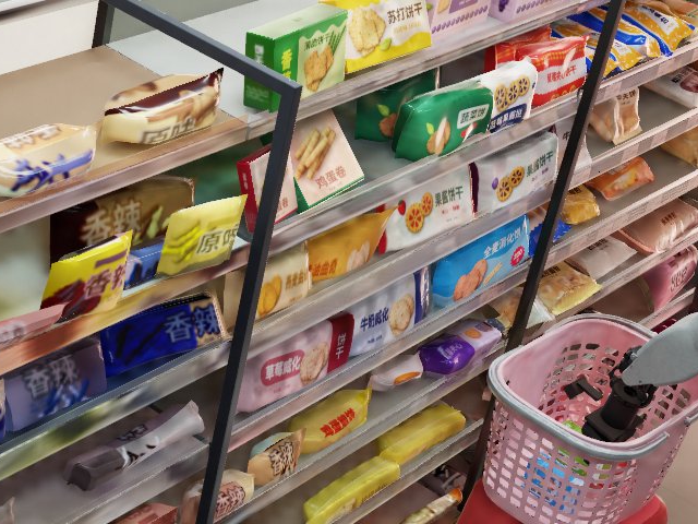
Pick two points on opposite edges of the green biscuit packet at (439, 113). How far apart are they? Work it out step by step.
Real size: about 10.3 cm
Edges: (432, 90), (452, 151)
Size in the image = sqrt((452 - 432)^2 + (151 - 90)^2) = 64 px
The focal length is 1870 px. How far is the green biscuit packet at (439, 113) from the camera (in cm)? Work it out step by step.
Distance = focal length * real size / size in the image = 1870 * 10.3 / 64 = 301.0 cm
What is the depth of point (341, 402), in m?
3.188
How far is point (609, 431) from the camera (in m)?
3.228
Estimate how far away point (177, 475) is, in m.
2.728
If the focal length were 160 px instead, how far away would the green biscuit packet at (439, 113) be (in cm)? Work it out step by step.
Distance = focal length * real size / size in the image = 160 * 10.3 / 64 = 25.8 cm
